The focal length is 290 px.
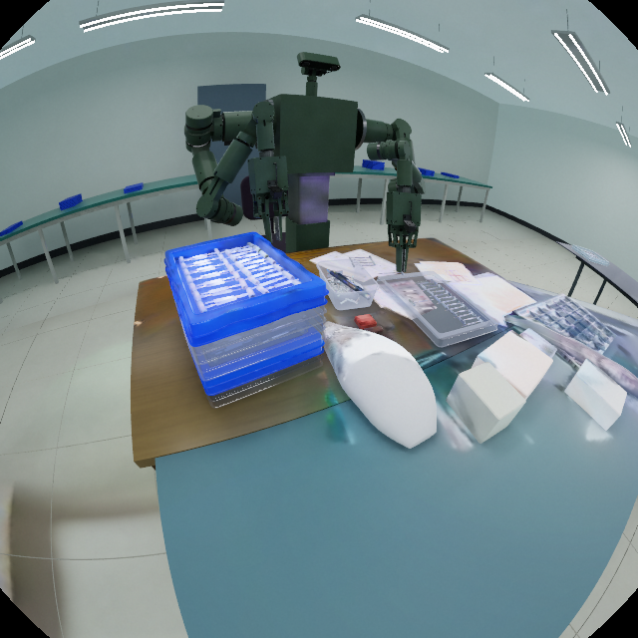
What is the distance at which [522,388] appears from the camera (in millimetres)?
421

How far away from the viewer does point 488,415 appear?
0.38 metres

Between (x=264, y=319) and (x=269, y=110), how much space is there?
1.812 ft

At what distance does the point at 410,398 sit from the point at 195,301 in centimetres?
36.4

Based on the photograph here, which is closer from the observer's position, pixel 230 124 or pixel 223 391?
pixel 223 391

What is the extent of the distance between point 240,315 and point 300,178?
754mm

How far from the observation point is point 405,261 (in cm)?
79.3

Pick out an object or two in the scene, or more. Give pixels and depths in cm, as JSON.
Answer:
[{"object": "white carton", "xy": [524, 360], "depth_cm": 48.1}]

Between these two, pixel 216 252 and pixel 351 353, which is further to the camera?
pixel 216 252

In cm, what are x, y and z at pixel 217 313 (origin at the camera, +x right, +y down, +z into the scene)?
(-13.8, -0.7, 37.5)

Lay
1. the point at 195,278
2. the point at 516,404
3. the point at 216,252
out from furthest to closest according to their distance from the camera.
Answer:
the point at 216,252, the point at 195,278, the point at 516,404

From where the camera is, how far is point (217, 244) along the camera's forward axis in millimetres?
597

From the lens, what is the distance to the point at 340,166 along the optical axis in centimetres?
96.3

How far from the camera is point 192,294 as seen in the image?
0.44m

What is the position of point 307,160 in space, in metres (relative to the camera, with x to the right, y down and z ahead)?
(-0.040, -0.550, 0.898)

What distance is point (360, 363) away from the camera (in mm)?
475

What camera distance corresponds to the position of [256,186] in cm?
64.7

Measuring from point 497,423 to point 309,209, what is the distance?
934 mm
